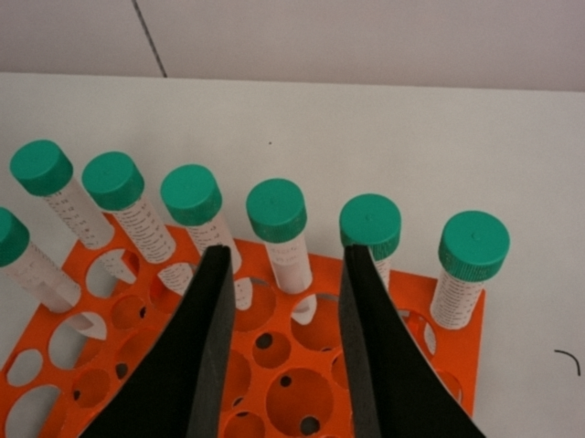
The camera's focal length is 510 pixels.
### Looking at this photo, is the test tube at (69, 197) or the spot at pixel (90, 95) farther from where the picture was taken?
I think the spot at pixel (90, 95).

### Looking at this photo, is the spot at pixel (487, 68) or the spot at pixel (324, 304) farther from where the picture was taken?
I think the spot at pixel (487, 68).

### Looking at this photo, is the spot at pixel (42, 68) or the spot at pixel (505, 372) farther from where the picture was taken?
I think the spot at pixel (42, 68).

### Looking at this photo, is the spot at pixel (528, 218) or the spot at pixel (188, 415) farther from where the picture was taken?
I think the spot at pixel (528, 218).

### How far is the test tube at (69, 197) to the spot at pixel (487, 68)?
Close to 30.9 centimetres.

